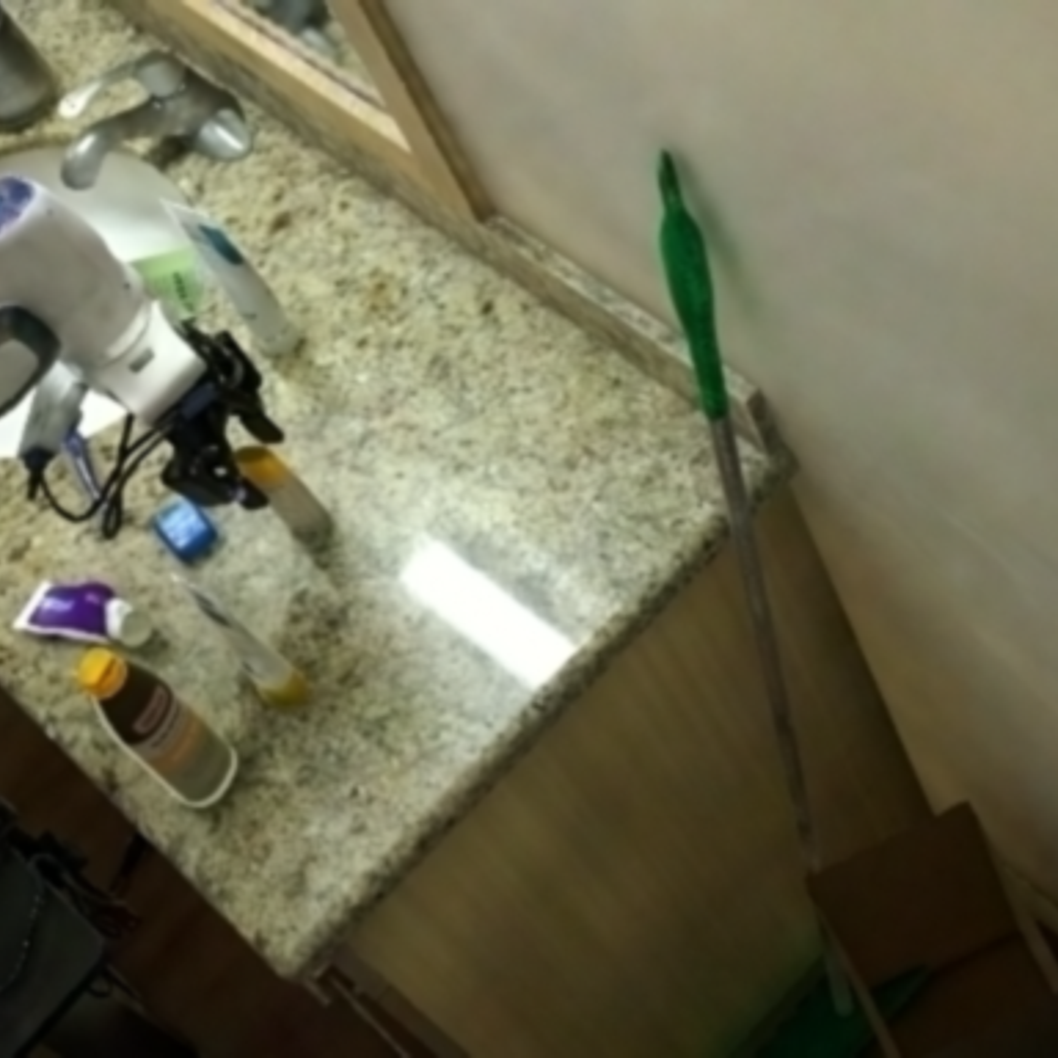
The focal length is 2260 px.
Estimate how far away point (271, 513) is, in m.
1.91
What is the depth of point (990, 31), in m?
1.03
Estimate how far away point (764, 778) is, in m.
2.10
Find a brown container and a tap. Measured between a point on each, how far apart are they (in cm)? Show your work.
Brown container: at (932, 872), depth ≈ 221.2 cm
Tap: at (199, 100), depth ≈ 213.9 cm
Difference across the image ≈ 102.7 cm
Depth difference = 221.2 − 213.9 = 7.3 cm
Total distance = √(difference across the image² + depth difference²) = √(102.7² + 7.3²) = 103.0 cm
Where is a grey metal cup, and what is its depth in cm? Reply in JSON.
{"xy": [20, 78], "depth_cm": 222.2}
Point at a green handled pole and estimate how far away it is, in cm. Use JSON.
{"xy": [681, 238], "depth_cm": 149.9}
